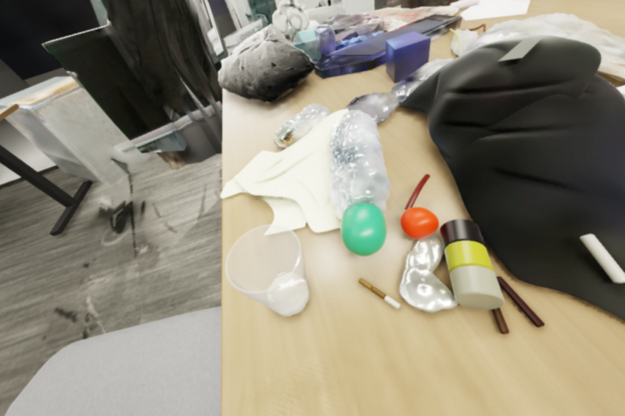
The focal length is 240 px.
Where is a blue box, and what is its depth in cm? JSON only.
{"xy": [417, 50], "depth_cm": 61.2}
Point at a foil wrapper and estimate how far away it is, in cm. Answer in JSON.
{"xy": [419, 279], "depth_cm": 28.8}
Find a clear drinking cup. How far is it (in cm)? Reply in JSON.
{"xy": [275, 276], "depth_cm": 33.1}
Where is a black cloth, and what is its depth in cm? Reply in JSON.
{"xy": [545, 146], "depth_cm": 30.5}
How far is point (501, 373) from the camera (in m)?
0.23
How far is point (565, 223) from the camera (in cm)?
28.1
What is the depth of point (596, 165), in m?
0.29
